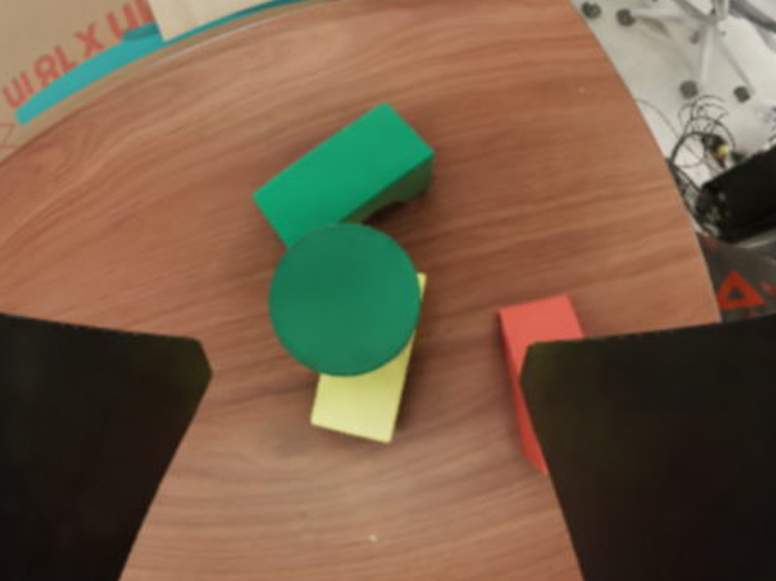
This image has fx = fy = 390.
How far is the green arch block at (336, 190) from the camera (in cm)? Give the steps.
True size ≈ 5.9 cm
Edges: (275, 232), (418, 136)
Size in the image = √((418 − 275)² + (232 − 136)²) = 172 px
Distance = focal length × true size / size in the image = 390 × 5.9 / 172 = 13.4 cm
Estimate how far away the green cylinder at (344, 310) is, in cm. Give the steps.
True size ≈ 2.9 cm
Edges: (344, 223), (344, 377)
Size in the image = 377 − 223 = 154 px
Distance = focal length × true size / size in the image = 390 × 2.9 / 154 = 7.3 cm
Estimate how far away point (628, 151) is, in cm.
16.1
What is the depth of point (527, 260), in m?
0.151
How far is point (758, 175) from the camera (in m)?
0.696
